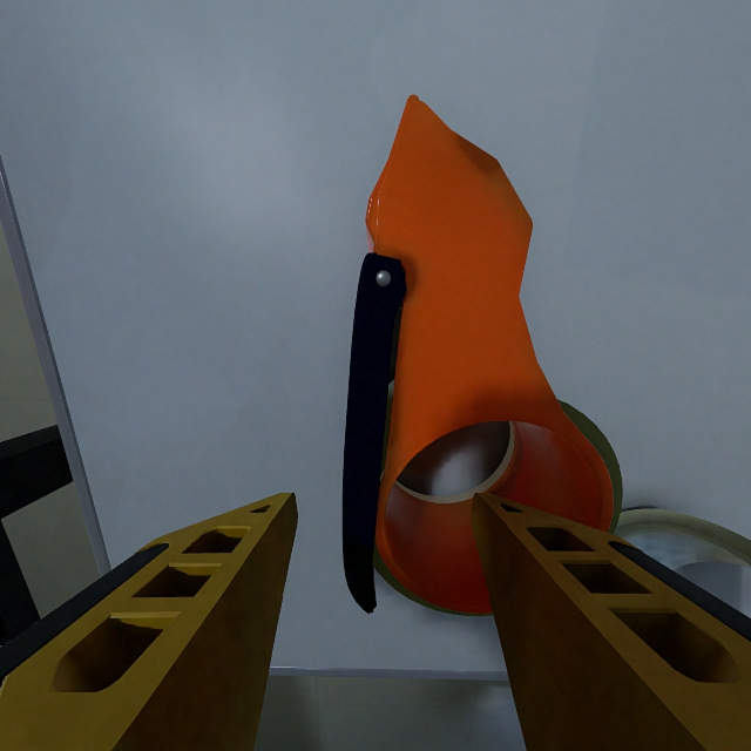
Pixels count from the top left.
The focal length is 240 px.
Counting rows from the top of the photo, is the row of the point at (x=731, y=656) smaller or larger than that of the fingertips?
larger
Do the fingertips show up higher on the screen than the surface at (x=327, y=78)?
no
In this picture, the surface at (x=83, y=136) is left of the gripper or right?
left
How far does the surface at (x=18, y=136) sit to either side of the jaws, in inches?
6.5 left
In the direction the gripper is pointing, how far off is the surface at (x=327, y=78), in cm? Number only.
7.7
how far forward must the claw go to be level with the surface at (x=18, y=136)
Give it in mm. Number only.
76
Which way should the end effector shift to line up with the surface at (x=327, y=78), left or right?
left
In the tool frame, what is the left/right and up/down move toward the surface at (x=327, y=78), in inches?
0.9 left / 6.1 up
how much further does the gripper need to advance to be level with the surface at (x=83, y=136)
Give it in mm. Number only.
76
